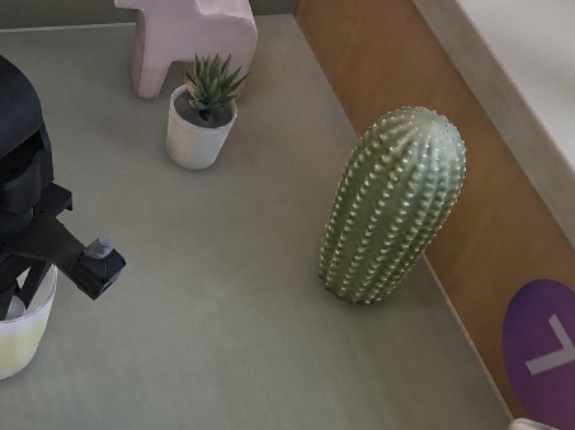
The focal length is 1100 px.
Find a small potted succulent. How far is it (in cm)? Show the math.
Position in the image: (198, 140)
Edge pixels: (170, 100), (234, 119)
Span in pixels = √((234 - 170)² + (119 - 100)²) = 67 px
Actual span ≈ 6.0 cm
Depth = focal length · actual span / span in pixels = 1100 · 6.0 / 67 = 98.5 cm
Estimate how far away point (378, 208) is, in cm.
83.7
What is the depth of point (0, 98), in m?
0.668
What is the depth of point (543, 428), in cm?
75.2
